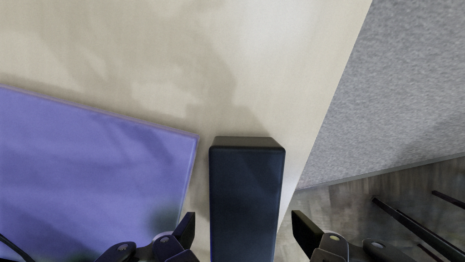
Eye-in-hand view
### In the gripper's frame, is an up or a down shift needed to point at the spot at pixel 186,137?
up

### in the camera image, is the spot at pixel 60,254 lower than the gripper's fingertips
Yes.

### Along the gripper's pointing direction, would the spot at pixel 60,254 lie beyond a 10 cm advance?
No.

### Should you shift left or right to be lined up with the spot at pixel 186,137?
left

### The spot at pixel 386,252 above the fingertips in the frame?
No.

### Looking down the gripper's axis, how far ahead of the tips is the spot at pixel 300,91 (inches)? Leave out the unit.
0.4

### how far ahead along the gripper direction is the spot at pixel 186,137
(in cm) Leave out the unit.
0.6

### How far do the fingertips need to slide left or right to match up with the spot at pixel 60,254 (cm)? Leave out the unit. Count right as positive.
-23.9

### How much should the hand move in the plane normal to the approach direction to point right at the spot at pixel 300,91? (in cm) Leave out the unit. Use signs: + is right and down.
[7.1, -13.4]

